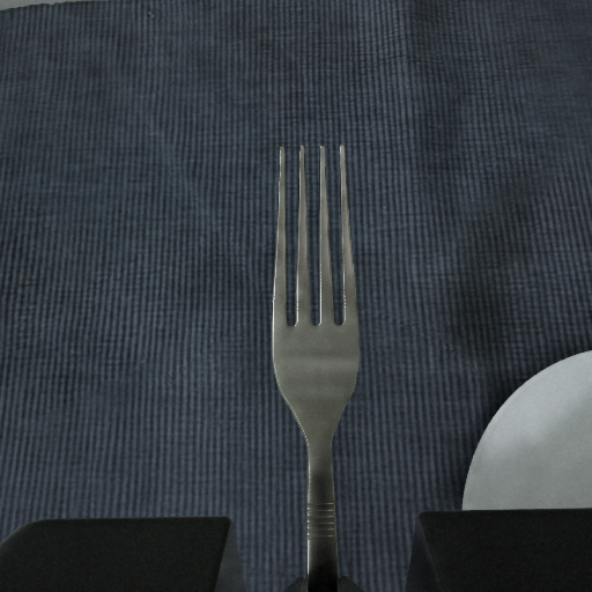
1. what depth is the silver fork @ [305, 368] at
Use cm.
Approximately 16.3 cm.
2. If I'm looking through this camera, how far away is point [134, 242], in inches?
Approximately 9.9 in.
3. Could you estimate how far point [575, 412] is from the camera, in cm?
Approximately 21.5 cm.
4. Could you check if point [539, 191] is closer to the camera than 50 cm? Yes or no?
Yes.
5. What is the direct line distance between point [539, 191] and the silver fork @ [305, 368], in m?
Approximately 0.151 m.
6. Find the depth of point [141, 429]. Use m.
Approximately 0.227 m.
